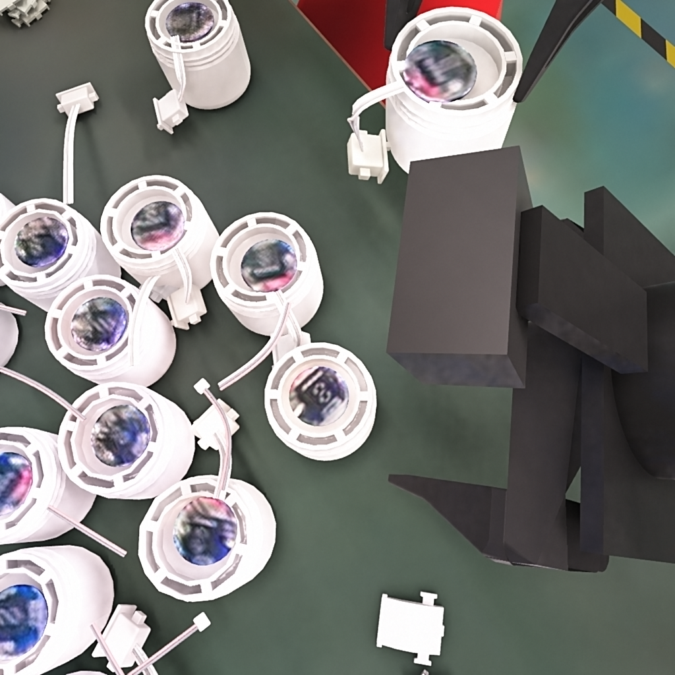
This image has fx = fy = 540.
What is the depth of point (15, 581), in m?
0.24
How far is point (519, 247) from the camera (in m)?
0.10
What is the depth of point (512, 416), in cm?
16.0
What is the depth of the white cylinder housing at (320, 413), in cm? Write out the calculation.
True size ≈ 5.6 cm
Edge pixels: (320, 342), (320, 459)
Apparent size = 459 − 342 = 117 px
Distance = focal length × true size / apparent size = 540 × 5.6 / 117 = 25.8 cm
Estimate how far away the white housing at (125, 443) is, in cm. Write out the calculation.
True size ≈ 6.5 cm
Edge pixels: (66, 414), (185, 473)
Apparent size = √((185 − 66)² + (473 − 414)²) = 133 px
Distance = focal length × true size / apparent size = 540 × 6.5 / 133 = 26.4 cm
